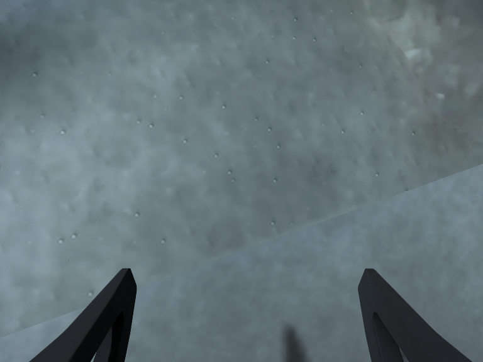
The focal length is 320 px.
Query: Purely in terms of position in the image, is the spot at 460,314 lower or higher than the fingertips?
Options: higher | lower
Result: lower
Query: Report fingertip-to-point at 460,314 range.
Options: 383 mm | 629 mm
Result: 383 mm
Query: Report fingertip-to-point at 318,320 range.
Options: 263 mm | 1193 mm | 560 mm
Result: 263 mm
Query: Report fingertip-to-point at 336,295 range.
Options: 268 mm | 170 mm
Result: 268 mm
